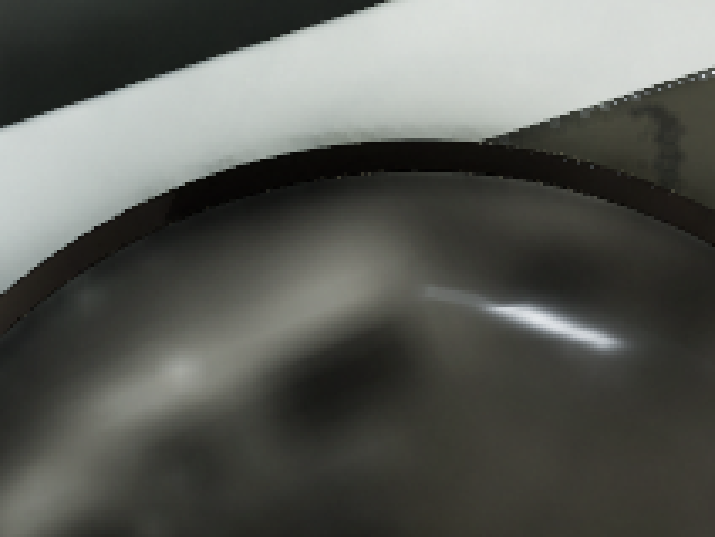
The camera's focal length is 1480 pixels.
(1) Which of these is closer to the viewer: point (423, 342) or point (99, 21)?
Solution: Point (423, 342)
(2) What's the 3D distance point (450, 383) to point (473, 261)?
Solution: 1.1 centimeters
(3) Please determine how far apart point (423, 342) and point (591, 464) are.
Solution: 1.8 centimeters
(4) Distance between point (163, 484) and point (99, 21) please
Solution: 6.6 centimeters
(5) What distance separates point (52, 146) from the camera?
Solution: 13.6 centimeters
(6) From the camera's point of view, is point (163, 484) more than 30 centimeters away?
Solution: No
